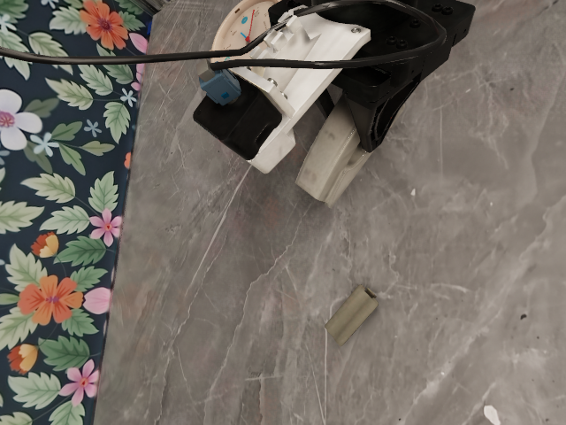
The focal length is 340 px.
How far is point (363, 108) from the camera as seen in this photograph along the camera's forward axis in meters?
0.197

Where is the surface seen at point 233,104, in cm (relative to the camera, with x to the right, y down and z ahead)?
(-2.4, -5.2, 16.2)

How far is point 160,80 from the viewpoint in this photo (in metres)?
0.611

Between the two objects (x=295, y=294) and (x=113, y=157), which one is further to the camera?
(x=113, y=157)

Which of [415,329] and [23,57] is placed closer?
[23,57]

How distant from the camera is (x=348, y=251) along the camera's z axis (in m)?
0.329

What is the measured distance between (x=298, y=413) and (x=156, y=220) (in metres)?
0.343

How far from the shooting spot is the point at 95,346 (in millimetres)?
546

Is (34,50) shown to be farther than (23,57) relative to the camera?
Yes

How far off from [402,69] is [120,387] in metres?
0.537

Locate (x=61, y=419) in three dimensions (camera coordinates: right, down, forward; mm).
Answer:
(-326, 304, 496)

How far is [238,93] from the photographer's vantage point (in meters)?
0.158

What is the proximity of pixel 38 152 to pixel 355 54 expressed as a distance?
537 mm

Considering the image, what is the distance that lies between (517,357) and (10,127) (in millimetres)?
660

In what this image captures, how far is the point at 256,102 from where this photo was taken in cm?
15.8

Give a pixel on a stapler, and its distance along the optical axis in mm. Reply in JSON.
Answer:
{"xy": [333, 156], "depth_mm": 247}

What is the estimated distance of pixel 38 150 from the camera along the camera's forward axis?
1.700 ft

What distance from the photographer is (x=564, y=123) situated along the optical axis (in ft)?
0.832
